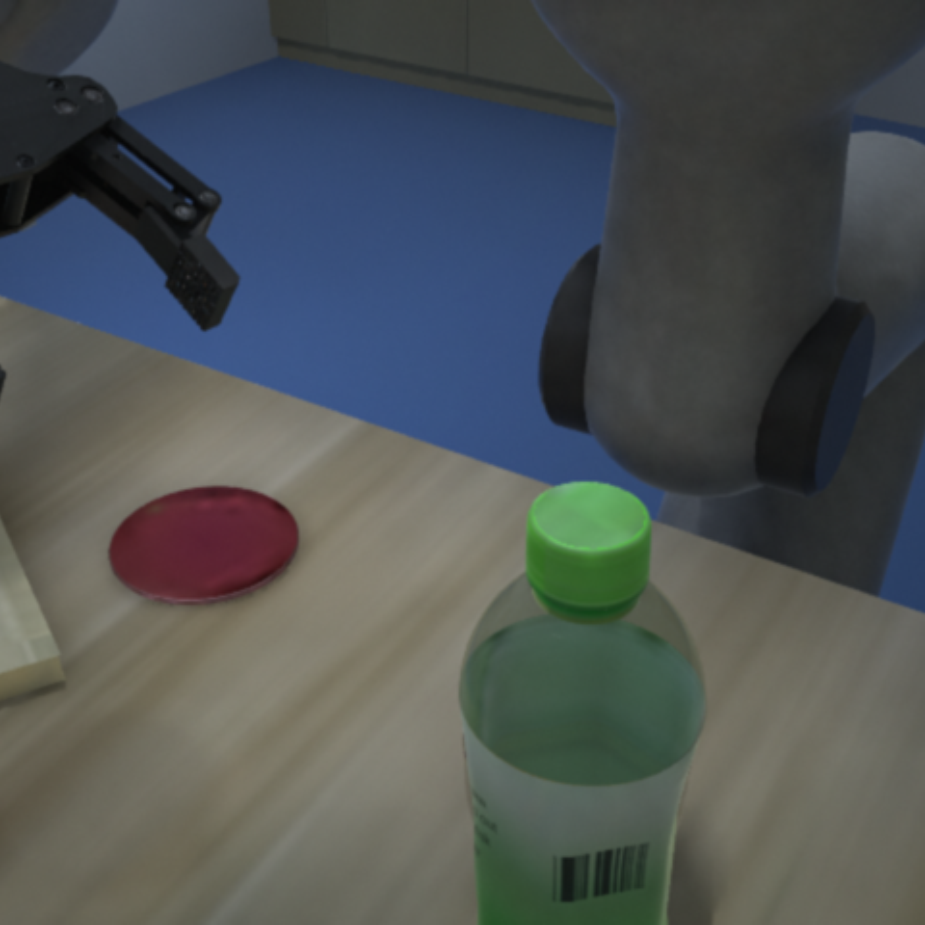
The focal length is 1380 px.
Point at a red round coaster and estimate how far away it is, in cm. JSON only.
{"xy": [168, 554], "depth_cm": 65.2}
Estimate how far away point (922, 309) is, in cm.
85.6
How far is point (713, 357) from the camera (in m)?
0.663
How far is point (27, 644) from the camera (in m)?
0.583
